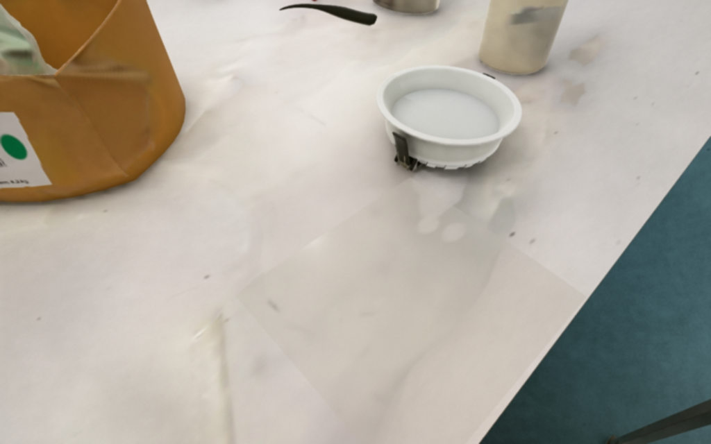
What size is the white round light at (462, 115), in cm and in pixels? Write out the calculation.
Physical size ≈ 15.2 cm
Edge pixels: (385, 119), (522, 113)
Size in the image = √((522 − 385)² + (119 − 113)²) = 137 px
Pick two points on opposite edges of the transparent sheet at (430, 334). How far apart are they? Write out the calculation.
Physical size ≈ 20.4 cm
Edge pixels: (315, 239), (504, 395)
Size in the image = √((504 − 315)² + (395 − 239)²) = 245 px
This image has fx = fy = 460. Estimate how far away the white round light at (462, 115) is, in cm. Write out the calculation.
Depth = focal length × physical size / size in the image = 460 × 15.2 / 137 = 51.0 cm
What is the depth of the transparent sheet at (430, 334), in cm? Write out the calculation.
Depth = focal length × physical size / size in the image = 460 × 20.4 / 245 = 38.3 cm
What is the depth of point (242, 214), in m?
0.464
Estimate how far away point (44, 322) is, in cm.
37.2
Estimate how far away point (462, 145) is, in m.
0.464
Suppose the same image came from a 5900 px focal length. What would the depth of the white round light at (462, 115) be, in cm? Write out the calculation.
Depth = focal length × physical size / size in the image = 5900 × 15.2 / 137 = 654.6 cm
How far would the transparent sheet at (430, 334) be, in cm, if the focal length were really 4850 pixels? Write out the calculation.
Depth = focal length × physical size / size in the image = 4850 × 20.4 / 245 = 403.8 cm
